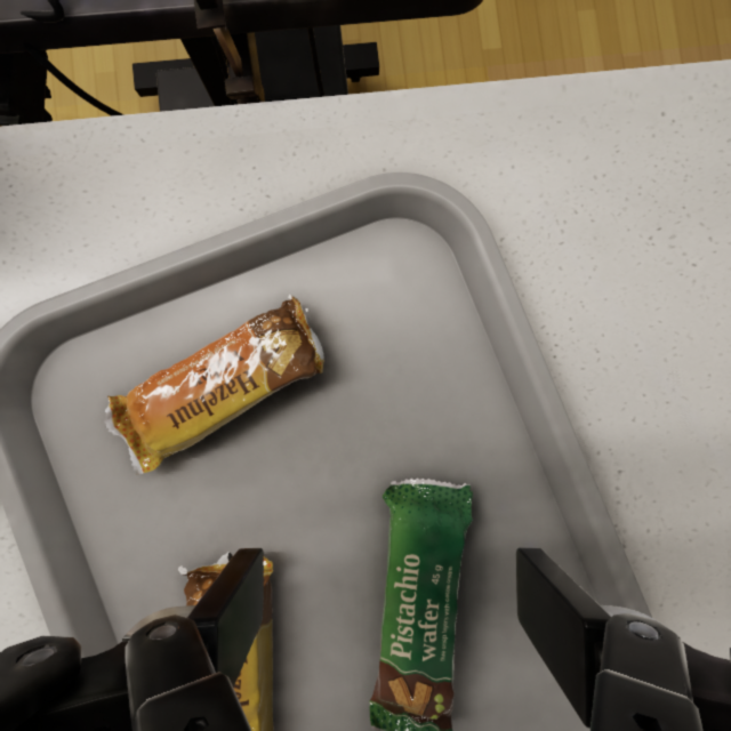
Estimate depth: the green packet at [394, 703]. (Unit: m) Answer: Roughly 0.205 metres
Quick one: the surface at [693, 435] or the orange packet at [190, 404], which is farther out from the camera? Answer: The surface at [693, 435]
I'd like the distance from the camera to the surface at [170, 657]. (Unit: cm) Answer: Roughly 6.7 centimetres
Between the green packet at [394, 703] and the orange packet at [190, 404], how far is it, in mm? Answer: Roughly 187 millimetres
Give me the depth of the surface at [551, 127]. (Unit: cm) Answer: Roughly 25.0 centimetres
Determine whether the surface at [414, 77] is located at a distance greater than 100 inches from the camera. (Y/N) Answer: N
